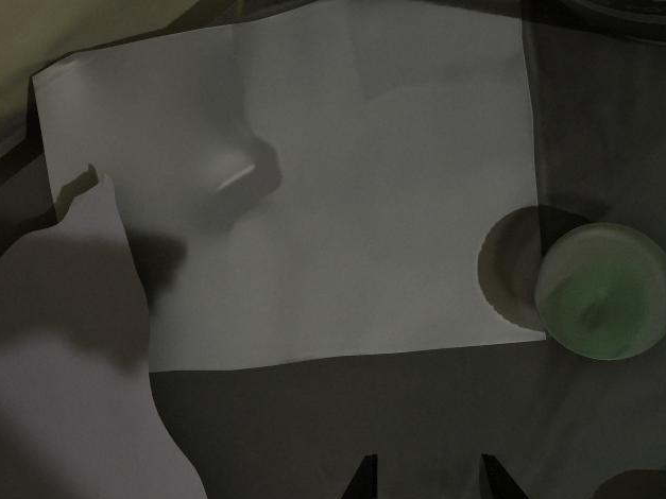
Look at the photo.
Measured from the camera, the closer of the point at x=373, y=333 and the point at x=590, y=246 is the point at x=590, y=246.
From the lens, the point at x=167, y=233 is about fourteen inches away.
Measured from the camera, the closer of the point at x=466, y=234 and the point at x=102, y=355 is the point at x=466, y=234.
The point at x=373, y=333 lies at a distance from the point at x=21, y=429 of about seven inches.
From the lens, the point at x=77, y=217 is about fourteen inches away.
